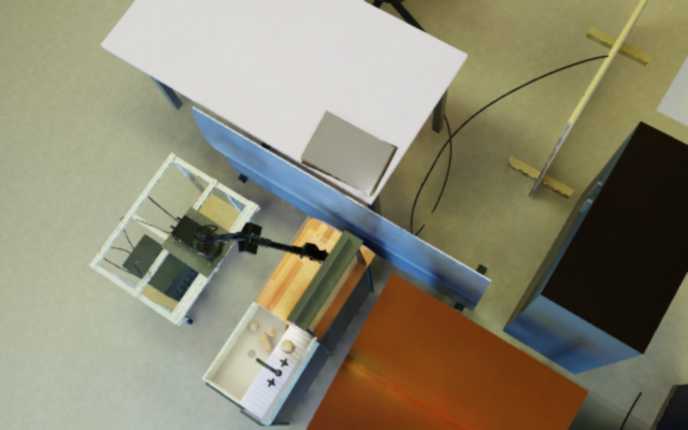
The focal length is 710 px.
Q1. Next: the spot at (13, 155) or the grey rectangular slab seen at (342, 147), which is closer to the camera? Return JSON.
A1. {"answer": "grey rectangular slab seen at (342, 147)"}

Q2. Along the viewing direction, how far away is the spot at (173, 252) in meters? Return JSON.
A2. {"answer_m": 2.71}

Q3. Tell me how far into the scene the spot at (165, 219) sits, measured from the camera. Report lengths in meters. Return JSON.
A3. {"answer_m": 3.40}

